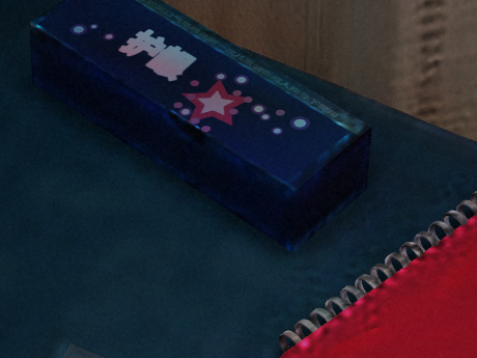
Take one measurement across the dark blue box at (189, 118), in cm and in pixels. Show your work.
True size ≈ 6.6 cm
Edges: (159, 166), (237, 45)
Apparent size = sqrt((237 - 159)^2 + (166 - 45)^2) = 144 px
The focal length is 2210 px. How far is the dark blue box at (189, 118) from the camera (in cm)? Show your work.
Depth = focal length * true size / apparent size = 2210 * 6.6 / 144 = 101.3 cm
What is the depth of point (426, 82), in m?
1.18
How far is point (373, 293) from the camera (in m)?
0.93
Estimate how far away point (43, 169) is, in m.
1.01
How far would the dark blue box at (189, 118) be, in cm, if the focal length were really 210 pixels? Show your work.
Depth = focal length * true size / apparent size = 210 * 6.6 / 144 = 9.6 cm
